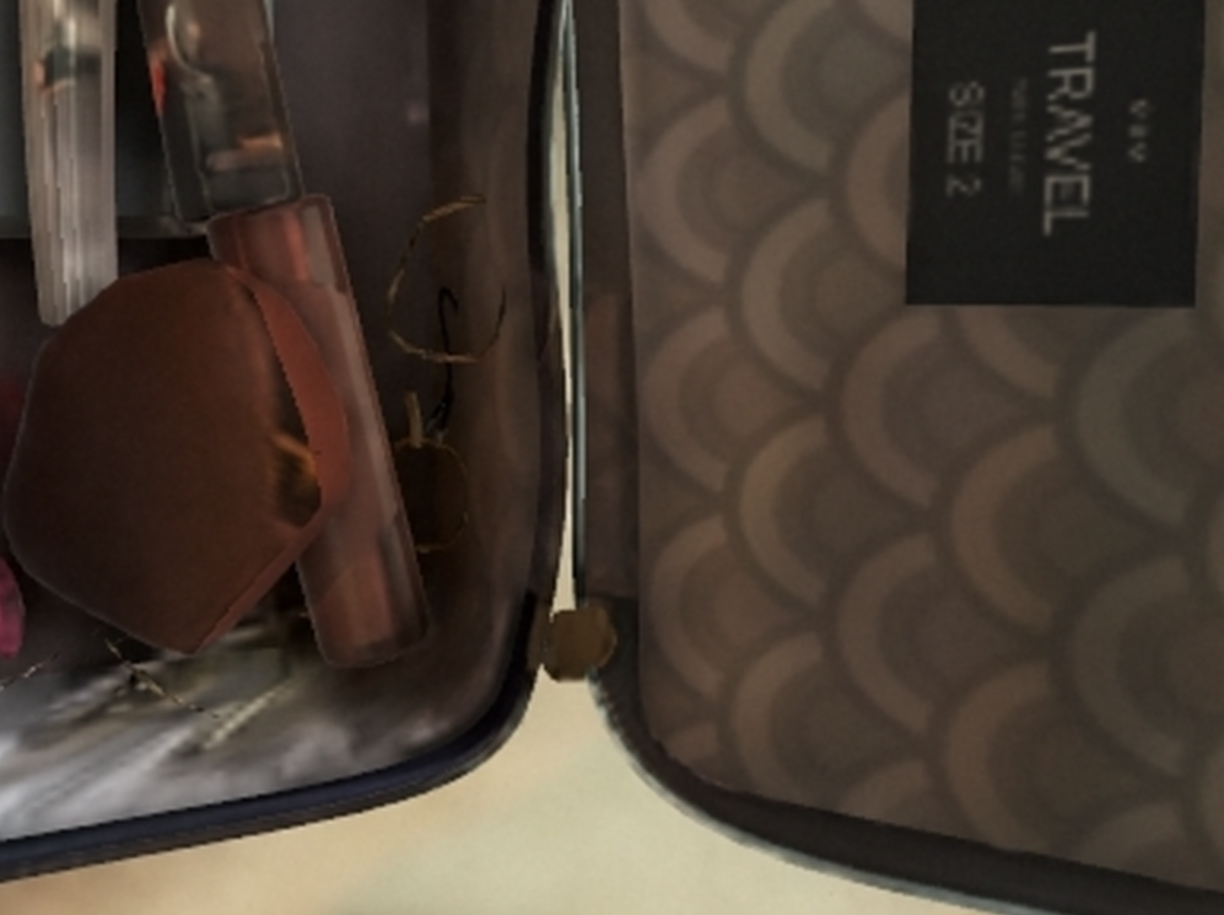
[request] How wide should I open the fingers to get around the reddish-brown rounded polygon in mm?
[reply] Somewhere near 55 mm.
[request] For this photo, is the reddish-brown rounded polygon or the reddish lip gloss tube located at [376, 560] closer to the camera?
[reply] It's the reddish-brown rounded polygon.
